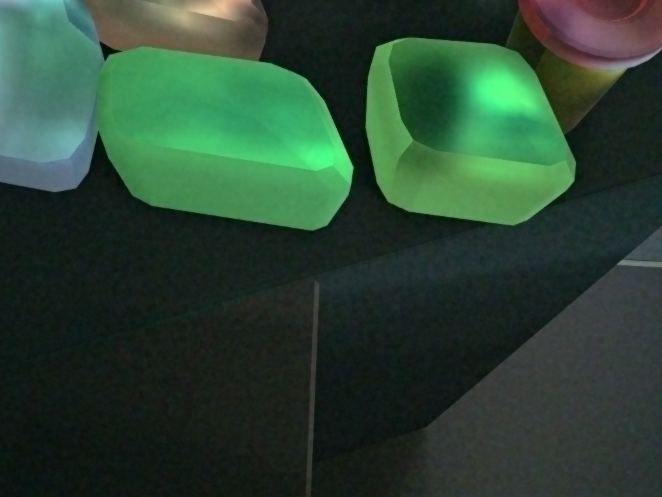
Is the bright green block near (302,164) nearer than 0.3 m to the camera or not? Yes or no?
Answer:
Yes
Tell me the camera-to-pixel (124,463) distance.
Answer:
The camera is 0.248 m from pixel (124,463).
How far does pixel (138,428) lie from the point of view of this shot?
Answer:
The depth is 0.251 m.
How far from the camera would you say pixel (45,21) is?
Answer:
0.234 m, roughly.
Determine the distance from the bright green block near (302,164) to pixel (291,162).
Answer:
It comes to 0.003 m.
